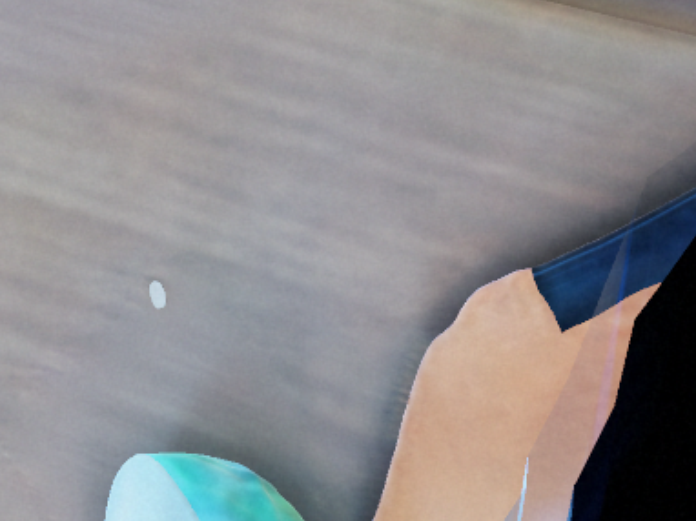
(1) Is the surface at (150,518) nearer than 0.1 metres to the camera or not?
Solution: No.
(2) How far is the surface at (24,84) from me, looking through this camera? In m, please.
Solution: 0.248 metres.
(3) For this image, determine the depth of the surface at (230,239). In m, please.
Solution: 0.237 metres.
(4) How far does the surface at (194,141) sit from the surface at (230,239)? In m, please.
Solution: 0.021 metres.
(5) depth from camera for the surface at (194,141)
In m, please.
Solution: 0.237 metres.
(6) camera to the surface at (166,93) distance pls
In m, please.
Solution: 0.238 metres.
